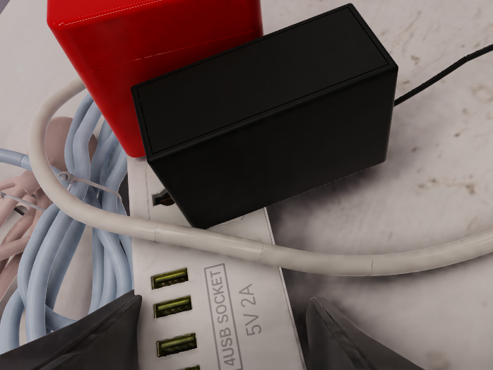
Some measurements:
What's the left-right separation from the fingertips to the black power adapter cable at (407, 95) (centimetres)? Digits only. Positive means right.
6.2
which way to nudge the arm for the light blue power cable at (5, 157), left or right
left
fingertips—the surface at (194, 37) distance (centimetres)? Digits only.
8.2
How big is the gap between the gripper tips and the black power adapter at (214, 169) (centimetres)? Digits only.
4.6
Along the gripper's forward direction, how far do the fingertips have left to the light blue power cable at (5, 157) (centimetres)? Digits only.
7.7
